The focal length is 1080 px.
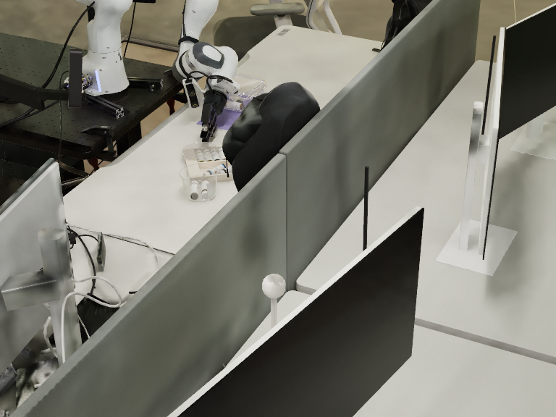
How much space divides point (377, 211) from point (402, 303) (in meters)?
1.05

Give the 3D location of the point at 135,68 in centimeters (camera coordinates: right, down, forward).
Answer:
(-51.7, -50.7, 392.2)

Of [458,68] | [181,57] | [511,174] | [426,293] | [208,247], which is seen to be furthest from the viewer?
[458,68]

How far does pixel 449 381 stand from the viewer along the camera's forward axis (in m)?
2.51

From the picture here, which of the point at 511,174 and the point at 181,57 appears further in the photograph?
the point at 181,57

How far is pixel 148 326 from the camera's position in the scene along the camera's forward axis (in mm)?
2166

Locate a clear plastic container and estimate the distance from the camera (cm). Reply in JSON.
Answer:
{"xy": [203, 184], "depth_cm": 315.6}

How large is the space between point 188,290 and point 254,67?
6.023 feet

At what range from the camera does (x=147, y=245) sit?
299.4cm

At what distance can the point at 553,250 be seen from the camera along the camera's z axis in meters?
2.96

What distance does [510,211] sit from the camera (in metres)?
3.13

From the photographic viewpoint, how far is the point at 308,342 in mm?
1821

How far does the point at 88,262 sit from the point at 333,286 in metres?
1.25

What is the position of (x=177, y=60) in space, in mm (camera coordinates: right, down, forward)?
(-336, -492, 3604)

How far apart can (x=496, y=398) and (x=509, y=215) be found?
794 millimetres

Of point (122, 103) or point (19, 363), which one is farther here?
point (122, 103)

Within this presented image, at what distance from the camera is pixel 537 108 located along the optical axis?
10.988 feet

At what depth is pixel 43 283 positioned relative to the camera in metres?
2.31
